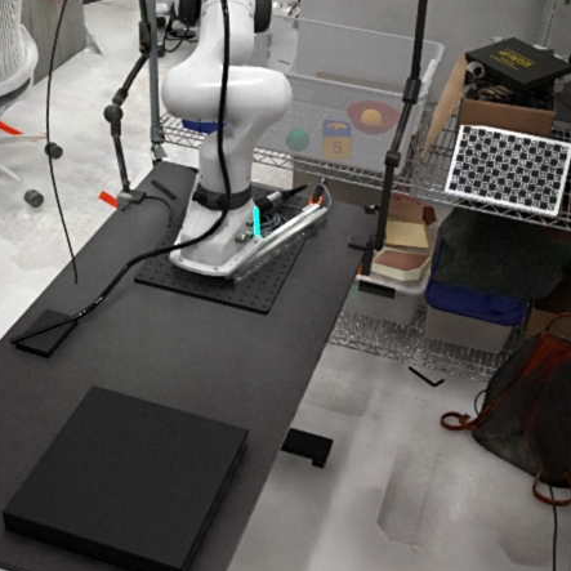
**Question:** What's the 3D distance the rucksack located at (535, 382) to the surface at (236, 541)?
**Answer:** 131 cm.

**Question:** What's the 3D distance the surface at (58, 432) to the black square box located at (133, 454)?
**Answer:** 14 cm.

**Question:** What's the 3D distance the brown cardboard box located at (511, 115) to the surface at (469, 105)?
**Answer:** 11 cm.

